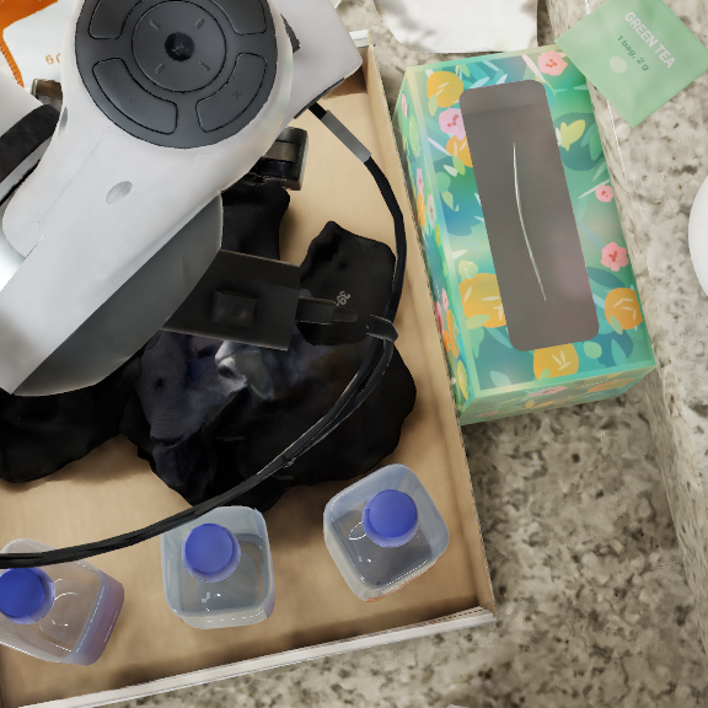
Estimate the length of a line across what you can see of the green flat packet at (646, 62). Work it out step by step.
Physical size ~ 7.5 cm
Opposite edges: (596, 8), (675, 94)
Size in the image = sqrt((675 - 596)**2 + (94 - 8)**2) = 117 px
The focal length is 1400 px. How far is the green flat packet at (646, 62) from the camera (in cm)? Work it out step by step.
Depth = focal length * physical size / size in the image = 1400 * 7.5 / 117 = 89.7 cm
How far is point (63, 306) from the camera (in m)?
0.501
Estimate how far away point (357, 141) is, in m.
0.676
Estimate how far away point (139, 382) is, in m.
0.894
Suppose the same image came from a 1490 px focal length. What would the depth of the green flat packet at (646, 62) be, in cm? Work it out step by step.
Depth = focal length * physical size / size in the image = 1490 * 7.5 / 117 = 95.5 cm
